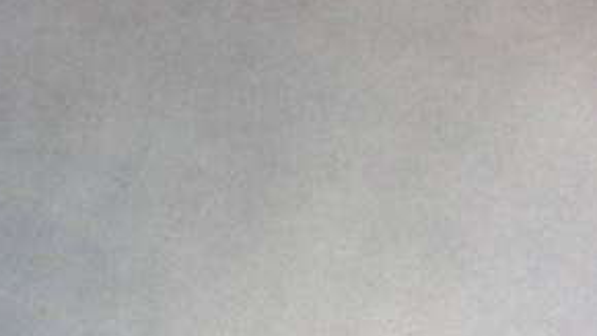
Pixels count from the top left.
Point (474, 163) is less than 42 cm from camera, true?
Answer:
yes
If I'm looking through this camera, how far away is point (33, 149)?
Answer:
~19.8 cm
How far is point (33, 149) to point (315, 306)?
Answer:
~4.4 cm
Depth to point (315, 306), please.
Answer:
~20.8 cm
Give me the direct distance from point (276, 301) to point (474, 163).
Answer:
~3.3 cm
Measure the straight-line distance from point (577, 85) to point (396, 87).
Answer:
~2.5 cm
